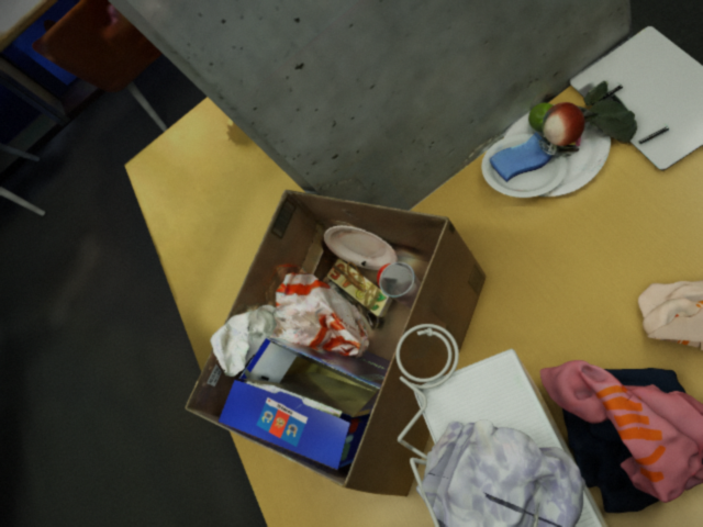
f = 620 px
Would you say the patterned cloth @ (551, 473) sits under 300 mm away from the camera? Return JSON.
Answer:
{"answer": false}
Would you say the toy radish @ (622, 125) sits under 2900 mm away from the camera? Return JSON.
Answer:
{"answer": true}
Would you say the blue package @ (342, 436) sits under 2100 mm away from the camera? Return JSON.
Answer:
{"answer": true}
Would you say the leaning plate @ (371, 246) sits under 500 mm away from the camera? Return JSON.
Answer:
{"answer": false}
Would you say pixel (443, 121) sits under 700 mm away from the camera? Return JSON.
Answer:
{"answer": false}
